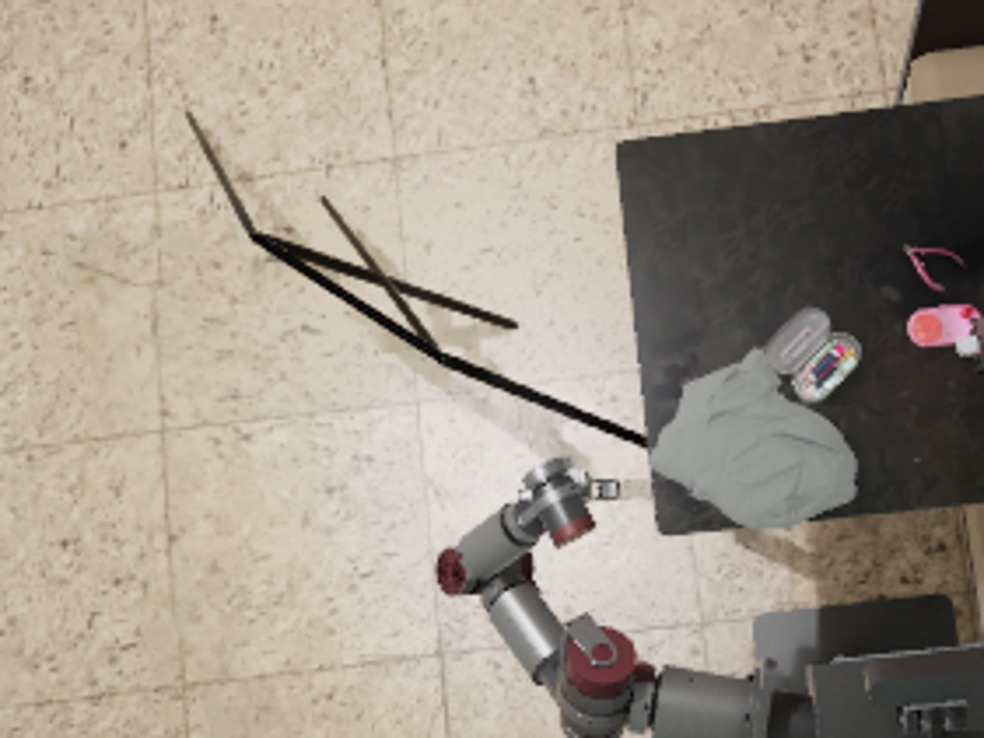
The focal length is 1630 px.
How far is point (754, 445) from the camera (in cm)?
270.9
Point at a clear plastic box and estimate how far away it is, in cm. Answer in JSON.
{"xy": [814, 330], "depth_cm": 272.3}
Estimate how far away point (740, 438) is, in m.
2.713
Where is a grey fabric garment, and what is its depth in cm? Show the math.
Position in the image: (723, 417)
Edge pixels: (682, 385), (808, 517)
Apparent span = √((808 − 682)² + (517 − 385)²) = 182 px
Real span ≈ 30.3 cm
Depth = focal length × real span / apparent span = 1630 × 30.3 / 182 = 271.4 cm
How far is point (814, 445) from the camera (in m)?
2.705
